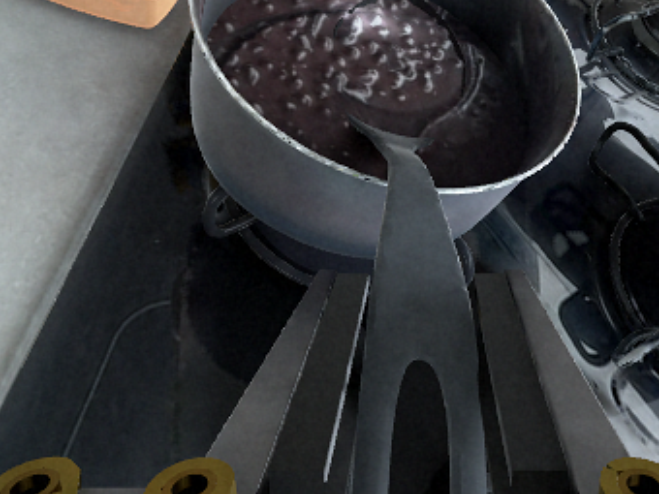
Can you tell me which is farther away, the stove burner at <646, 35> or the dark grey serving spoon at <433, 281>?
The stove burner
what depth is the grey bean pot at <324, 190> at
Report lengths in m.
Approx. 0.217 m
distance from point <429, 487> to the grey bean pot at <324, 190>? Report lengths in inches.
Approx. 6.4 in
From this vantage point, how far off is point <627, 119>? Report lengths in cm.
Approx. 44.7 cm
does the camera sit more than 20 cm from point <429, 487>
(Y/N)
Y
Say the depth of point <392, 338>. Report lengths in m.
Approx. 0.131 m
